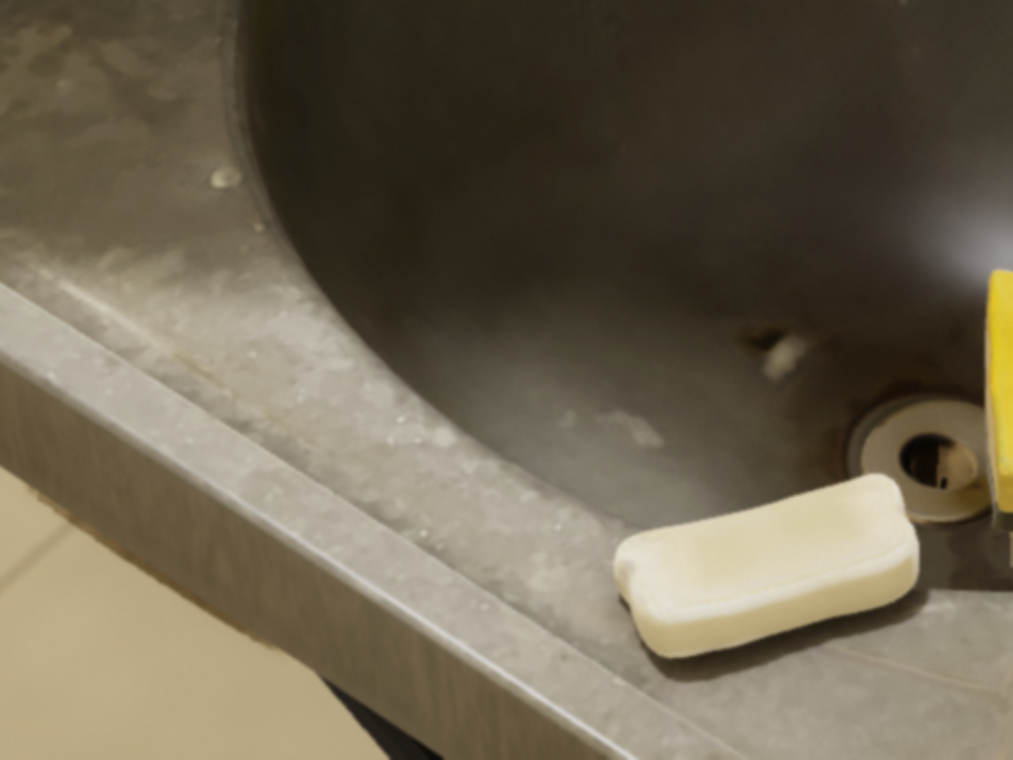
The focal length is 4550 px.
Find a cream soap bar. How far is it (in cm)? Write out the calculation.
Position in the image: (810, 559)
Edges: (629, 604), (915, 531)
Size in the image = √((915 − 629)² + (604 − 531)²) = 295 px
Physical size ≈ 8.6 cm
Distance = focal length × physical size / size in the image = 4550 × 8.6 / 295 = 132.6 cm
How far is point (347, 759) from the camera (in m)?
2.291
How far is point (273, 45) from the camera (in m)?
1.552
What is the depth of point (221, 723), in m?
2.311
